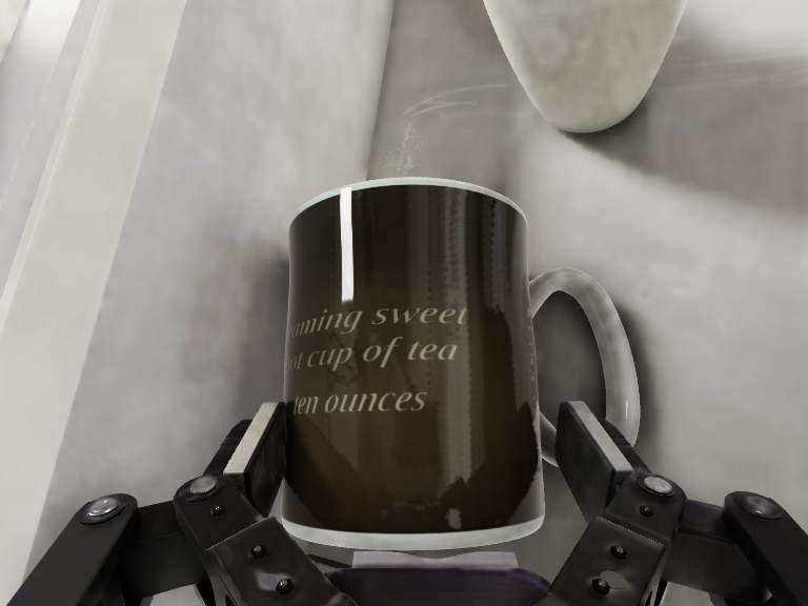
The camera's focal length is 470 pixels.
(1) Right or left: which way to slide the gripper toward the point at (644,383)?
(A) right (B) left
Solution: A
(2) Right or left: which way to slide the gripper toward the point at (536,259)?
(A) right (B) left
Solution: A
(3) Right or left: which way to slide the gripper toward the point at (643,206)?
(A) left (B) right
Solution: B
